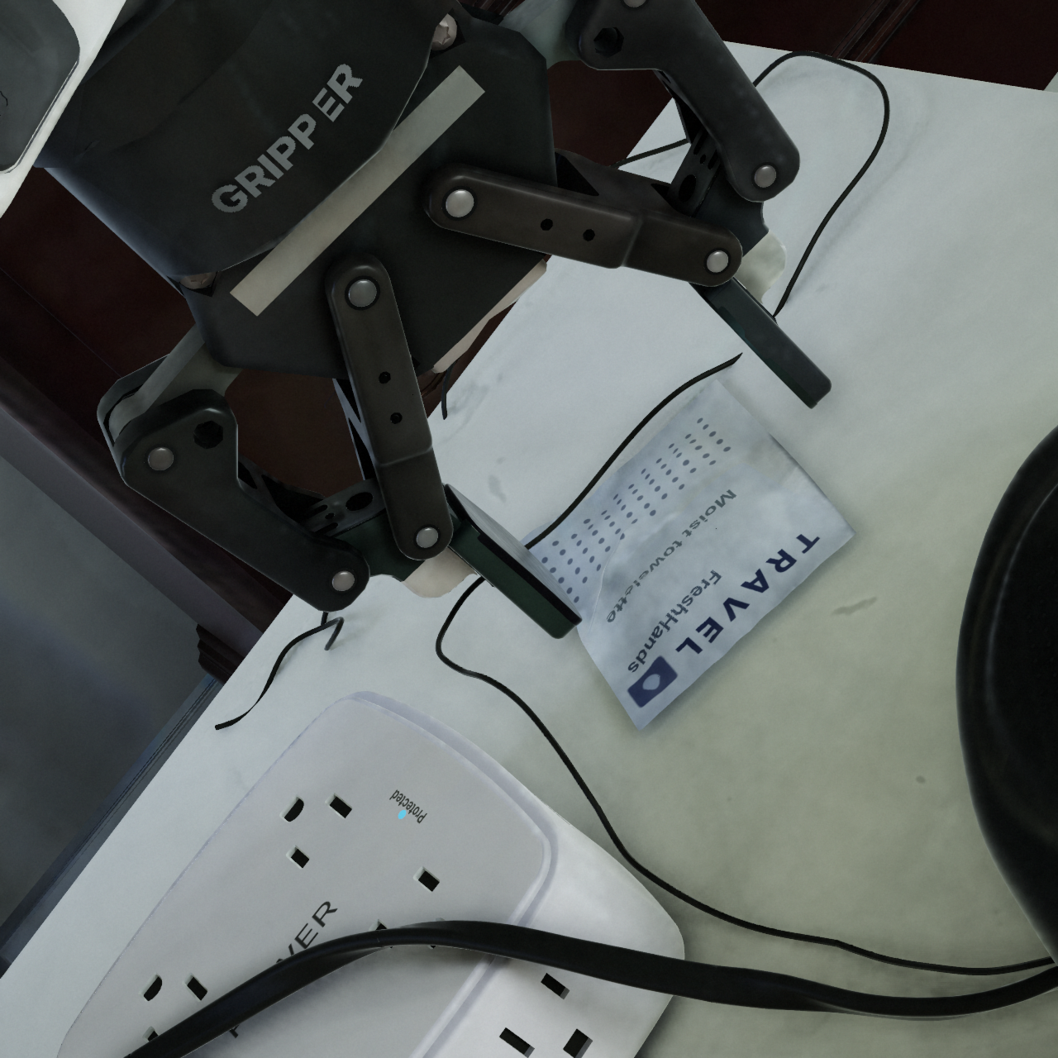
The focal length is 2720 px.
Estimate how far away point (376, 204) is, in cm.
50.8
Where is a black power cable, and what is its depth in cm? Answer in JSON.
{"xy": [303, 962], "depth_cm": 49.4}
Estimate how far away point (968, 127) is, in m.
0.605
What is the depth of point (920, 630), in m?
0.520
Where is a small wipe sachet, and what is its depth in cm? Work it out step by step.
Position in the image: (639, 583)
Opposite edges: (582, 642), (789, 453)
Span in the image = sqrt((789 - 582)^2 + (642 - 453)^2) = 280 px
Physical span: about 6.0 cm
Distance from the camera = focal length * physical span / span in the image = 2720 * 6.0 / 280 = 58.3 cm
